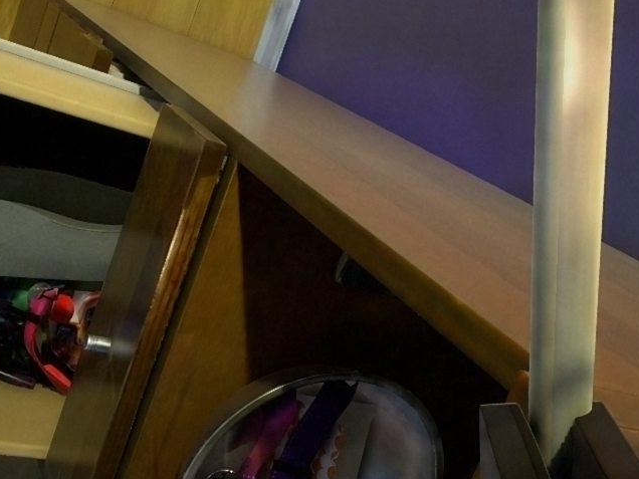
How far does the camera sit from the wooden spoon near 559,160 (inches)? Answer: 5.5 in
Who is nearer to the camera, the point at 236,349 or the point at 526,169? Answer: the point at 236,349
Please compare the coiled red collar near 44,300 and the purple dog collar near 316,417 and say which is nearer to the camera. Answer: the purple dog collar
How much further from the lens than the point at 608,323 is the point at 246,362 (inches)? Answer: 8.9 in
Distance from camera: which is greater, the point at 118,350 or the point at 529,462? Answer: the point at 118,350
